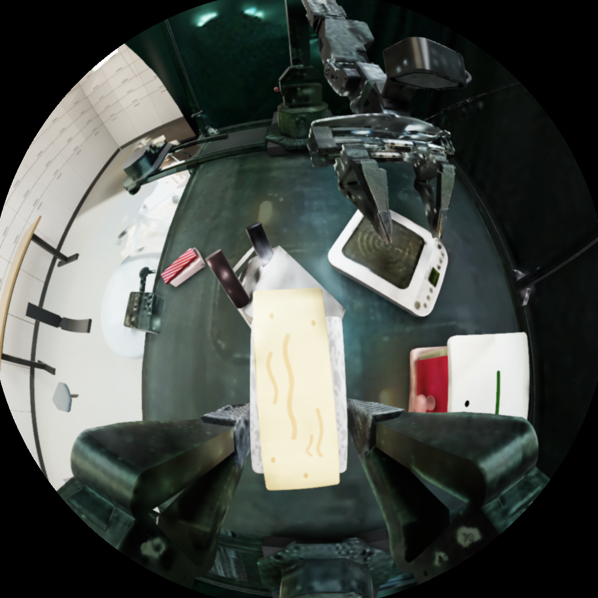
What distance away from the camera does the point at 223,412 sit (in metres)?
0.065

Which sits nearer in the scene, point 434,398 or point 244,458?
point 244,458

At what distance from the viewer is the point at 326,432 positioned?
0.198ft

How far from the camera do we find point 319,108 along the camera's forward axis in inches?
14.04

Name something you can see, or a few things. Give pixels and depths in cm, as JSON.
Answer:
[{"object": "striped block", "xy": [176, 270], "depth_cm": 32.1}, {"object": "knife handle", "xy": [253, 230], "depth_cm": 17.9}]

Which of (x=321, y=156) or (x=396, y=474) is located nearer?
(x=396, y=474)

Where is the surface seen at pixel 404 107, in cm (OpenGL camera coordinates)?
(8.9, 16.1, -11.2)

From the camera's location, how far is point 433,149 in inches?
5.45

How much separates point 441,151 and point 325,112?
38.2 centimetres

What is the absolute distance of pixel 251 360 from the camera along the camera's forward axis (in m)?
0.078

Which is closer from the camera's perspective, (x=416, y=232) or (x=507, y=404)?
(x=507, y=404)

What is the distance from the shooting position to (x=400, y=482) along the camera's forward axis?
4.5 centimetres

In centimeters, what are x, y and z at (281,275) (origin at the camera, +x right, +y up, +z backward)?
(-1.7, 2.3, -20.6)

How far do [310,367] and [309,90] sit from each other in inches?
21.98

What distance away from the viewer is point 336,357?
0.257 feet

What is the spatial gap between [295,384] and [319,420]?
15 mm

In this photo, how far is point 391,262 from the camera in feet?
0.967

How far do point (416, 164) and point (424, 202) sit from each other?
44mm
